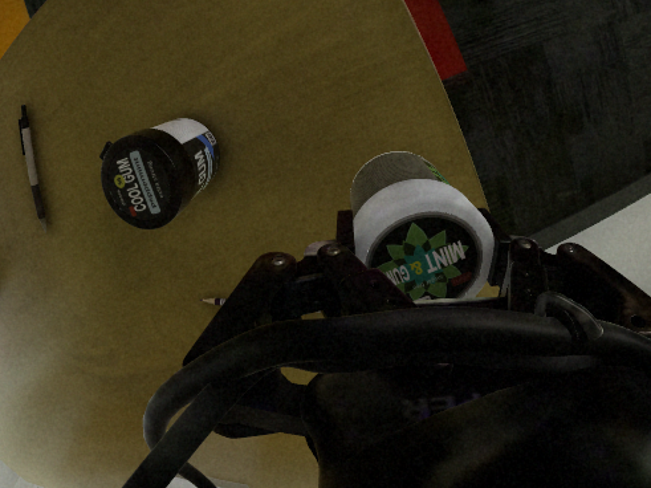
Input: Distance, please: fingertips to the pen near (29, 162).
[A] 0.17 m [B] 0.37 m [C] 0.11 m [D] 0.25 m
Output: [B]
Input: camera view, up or down, to get the fingers pointed at the jar near (196, 135)
[A] down [B] up
Output: [B]
Input: Which way, and how far, should the hand shift sideways to be centered on the jar near (196, 135)?
[A] left 0.14 m [B] right 0.14 m
Output: [A]
